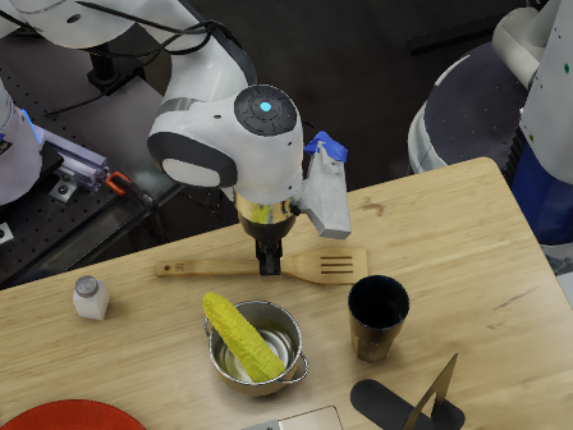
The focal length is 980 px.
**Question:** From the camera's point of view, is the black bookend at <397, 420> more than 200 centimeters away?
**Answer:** no

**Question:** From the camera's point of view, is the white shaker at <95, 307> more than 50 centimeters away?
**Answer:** yes

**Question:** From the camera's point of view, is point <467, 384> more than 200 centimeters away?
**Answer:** no

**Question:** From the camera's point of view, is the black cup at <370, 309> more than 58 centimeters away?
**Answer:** yes

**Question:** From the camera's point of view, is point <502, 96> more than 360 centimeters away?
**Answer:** no

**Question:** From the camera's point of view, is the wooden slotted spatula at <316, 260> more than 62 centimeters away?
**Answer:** yes

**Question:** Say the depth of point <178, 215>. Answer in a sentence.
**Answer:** From the lens, point <178, 215> is about 242 centimeters away.

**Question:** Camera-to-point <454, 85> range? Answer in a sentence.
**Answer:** Relative to the camera, point <454, 85> sits at a depth of 219 centimeters.

